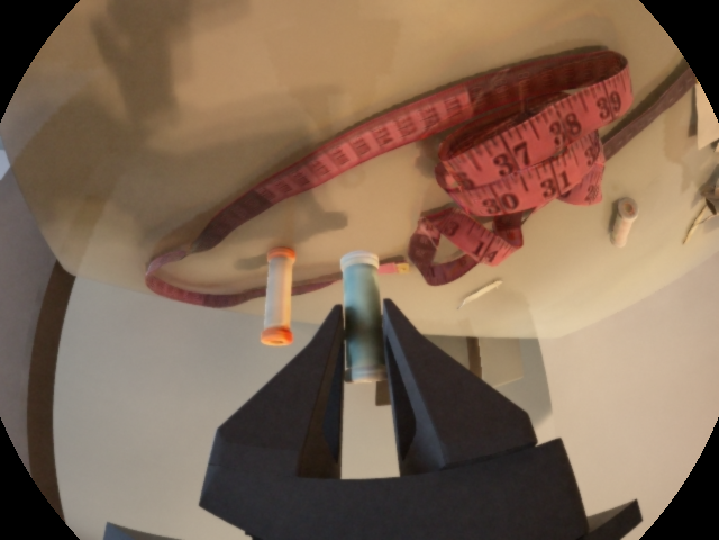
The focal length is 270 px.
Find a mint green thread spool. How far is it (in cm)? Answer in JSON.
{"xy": [363, 307], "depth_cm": 10.9}
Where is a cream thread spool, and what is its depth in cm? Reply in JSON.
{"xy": [283, 255], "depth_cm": 15.8}
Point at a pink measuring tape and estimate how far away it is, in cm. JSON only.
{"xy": [509, 182], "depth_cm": 8.5}
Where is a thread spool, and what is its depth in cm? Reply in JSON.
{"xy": [625, 207], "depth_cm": 13.1}
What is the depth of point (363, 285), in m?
0.113
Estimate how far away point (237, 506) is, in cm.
2.9
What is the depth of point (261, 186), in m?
0.111
